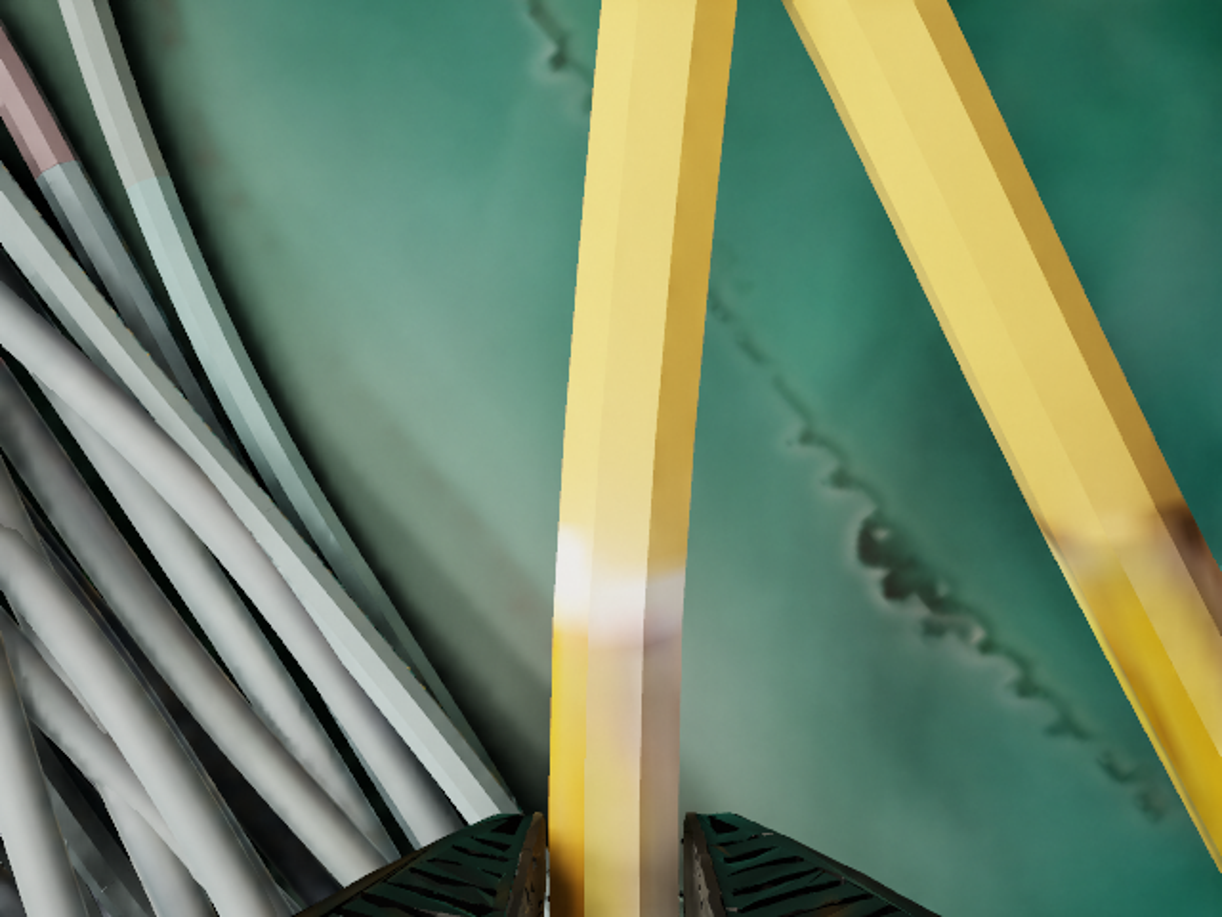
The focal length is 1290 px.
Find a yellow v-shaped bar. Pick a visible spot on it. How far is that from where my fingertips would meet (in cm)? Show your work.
Where the fingertips would meet: pixel (614, 844), depth ≈ 13.9 cm
Yellow v-shaped bar: pixel (615, 335), depth ≈ 12.4 cm
Forward = object depth − fingertip depth = 12.4 − 13.9 = -1.5 cm
Right of the fingertips ≈ 0.0 cm
Down from the fingertips ≈ -5.3 cm
Distance = √(forward² + right² + down²) = √((-1.5)² + 0.0² + (-5.3)²) = 5.5 cm
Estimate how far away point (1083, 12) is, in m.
0.18
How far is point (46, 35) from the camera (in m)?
0.18
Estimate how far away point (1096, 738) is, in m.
0.18
